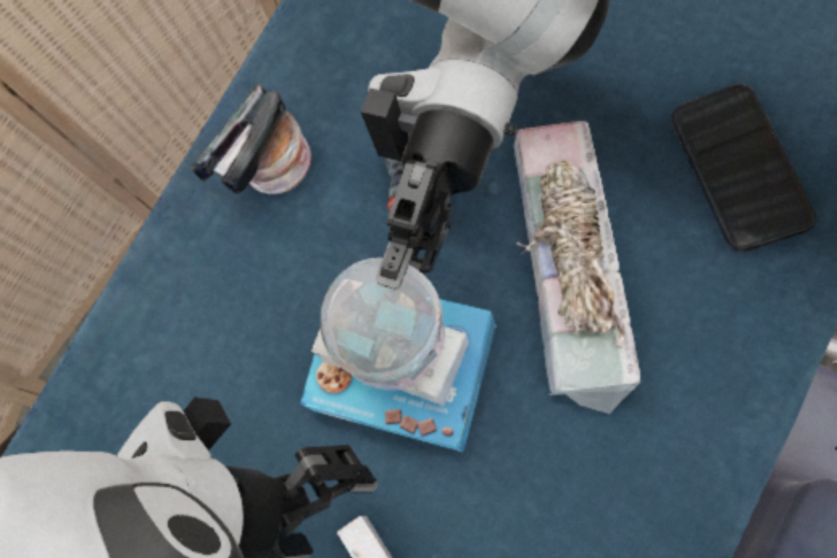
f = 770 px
How far does the black stapler @ (244,142) sit from the small white box @ (365,549)?
(A) 95 cm
(B) 44 cm
Answer:
(B)
Planning a pinch grasp: is the black stapler @ (244,142) narrower than the 9 cm finger gap?
(A) Yes
(B) No
Answer:
(A)
What is the longest measurement of the black smartphone @ (724,170)?
(A) 3 cm
(B) 17 cm
(C) 10 cm
(D) 5 cm
Answer:
(B)
